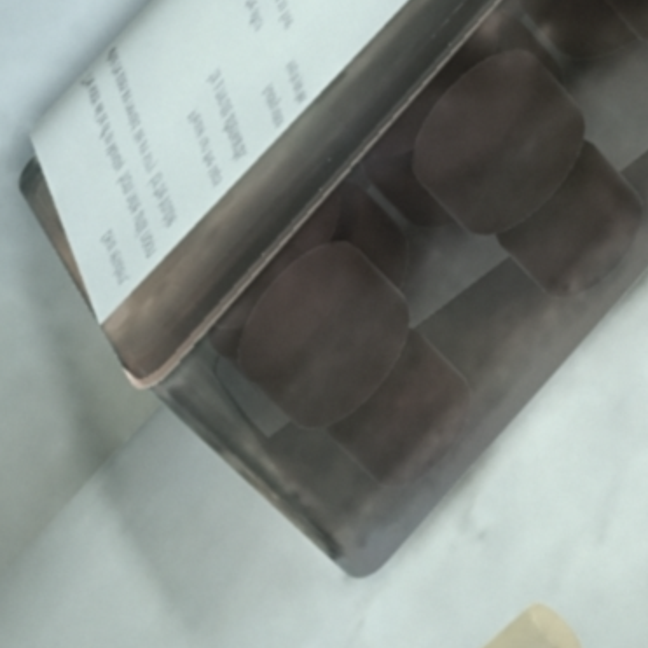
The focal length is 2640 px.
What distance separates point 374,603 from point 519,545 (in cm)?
3.7

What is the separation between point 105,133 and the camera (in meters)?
0.576

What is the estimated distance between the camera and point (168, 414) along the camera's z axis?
0.640 m

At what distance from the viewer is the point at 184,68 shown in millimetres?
567

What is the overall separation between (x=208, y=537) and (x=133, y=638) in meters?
0.028

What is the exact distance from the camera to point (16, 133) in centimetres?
61.1

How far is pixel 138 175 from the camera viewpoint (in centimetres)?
54.7

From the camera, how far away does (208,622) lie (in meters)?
0.568

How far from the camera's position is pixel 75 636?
60.4 cm

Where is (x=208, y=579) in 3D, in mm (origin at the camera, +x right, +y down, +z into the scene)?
(-25, 56, 579)

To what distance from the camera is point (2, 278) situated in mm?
622

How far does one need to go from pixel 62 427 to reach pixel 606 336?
0.164 m

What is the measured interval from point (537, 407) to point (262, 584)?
0.074 metres

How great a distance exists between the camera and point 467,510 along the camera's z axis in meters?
0.526

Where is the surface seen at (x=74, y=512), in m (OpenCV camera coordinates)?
(-0.061, 0.046, 0.642)

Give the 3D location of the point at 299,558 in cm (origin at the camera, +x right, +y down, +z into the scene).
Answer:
(-0.5, 4.9, 55.9)
